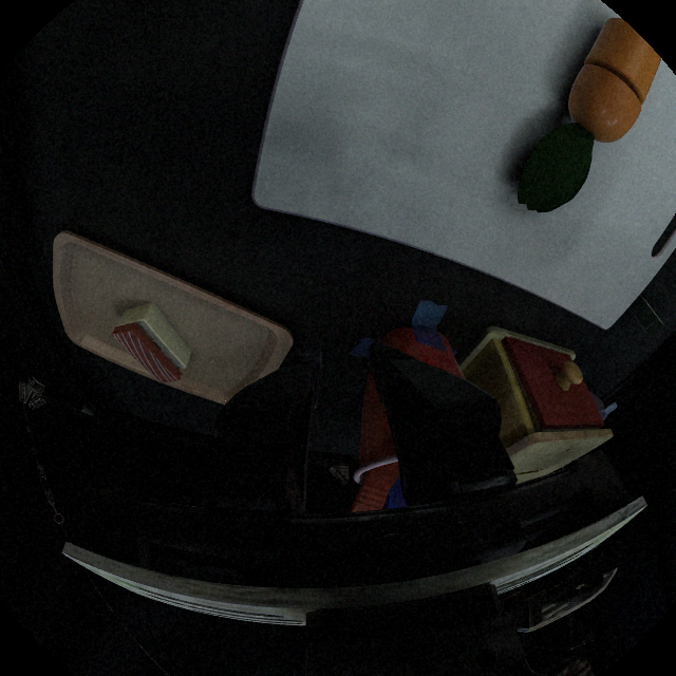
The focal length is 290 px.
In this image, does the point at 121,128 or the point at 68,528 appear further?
the point at 68,528

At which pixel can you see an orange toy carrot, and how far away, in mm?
[560,149], 96 mm

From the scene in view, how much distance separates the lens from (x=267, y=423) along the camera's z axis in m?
0.071

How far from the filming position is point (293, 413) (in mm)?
77

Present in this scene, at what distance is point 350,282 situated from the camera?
20.0 centimetres

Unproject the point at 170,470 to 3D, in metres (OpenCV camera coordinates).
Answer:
(-0.255, 0.202, 0.367)

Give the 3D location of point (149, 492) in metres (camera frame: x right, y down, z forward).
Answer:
(-0.279, 0.229, 0.333)

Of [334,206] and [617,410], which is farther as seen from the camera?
[617,410]

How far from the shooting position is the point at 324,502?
413 millimetres

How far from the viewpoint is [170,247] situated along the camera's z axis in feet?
0.564

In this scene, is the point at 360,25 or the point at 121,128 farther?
the point at 121,128

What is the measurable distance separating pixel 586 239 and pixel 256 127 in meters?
0.232

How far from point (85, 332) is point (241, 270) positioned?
20.5 cm

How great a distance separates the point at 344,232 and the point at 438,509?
0.507 ft

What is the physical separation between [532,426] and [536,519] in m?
0.154

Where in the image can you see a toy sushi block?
(145, 319)

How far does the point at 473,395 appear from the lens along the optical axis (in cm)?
7.7

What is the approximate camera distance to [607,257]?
0.536 feet

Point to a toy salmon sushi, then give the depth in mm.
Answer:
(135,346), 196 mm

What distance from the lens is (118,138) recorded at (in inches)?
4.34
